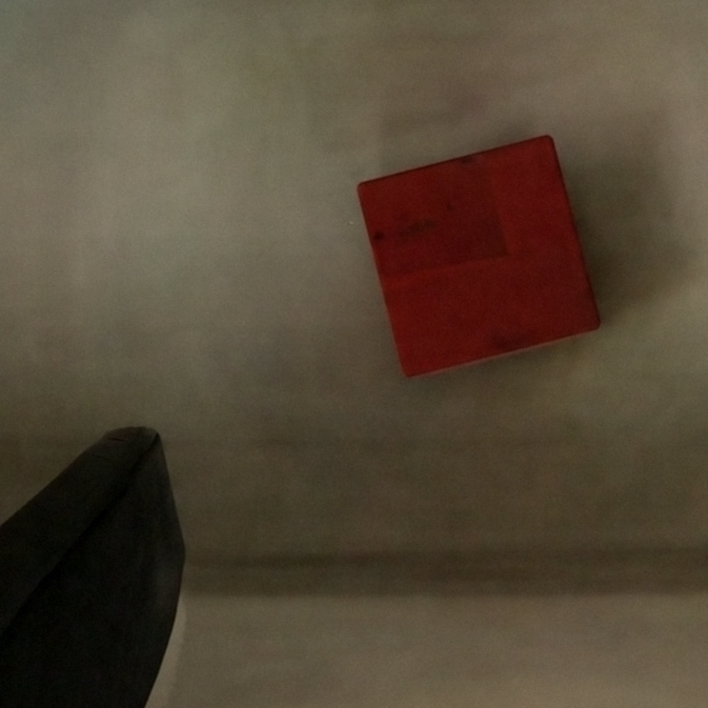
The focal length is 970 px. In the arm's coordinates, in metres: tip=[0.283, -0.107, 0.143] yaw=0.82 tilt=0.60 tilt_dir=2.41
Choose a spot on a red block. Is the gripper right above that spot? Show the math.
Red block: at (448, 245)
Going straight down, the gripper lands at: (481, 423)
Error right in the picture ≈ -0.008 m
Error up in the picture ≈ 0.046 m
Picture right, in the arm's axes = (cos(yaw), sin(yaw)) = (cos(0.82), sin(0.82)) = (0.682, 0.731)
Picture up, in the arm's axes = (-sin(yaw), cos(yaw)) = (-0.731, 0.682)
Move = error right · picture right + error up · picture up = -0.008 · (0.682, 0.731) + 0.046 · (-0.731, 0.682) = (-0.039, 0.026) m
New position = tip + move = (0.283, -0.107) + (-0.039, 0.026) = (0.244, -0.081) m
Length of the move = √((-0.039)² + 0.026²) = 0.047 m
Lined up (within 0.02 m)? 0.047 ≥ 0.02, so no
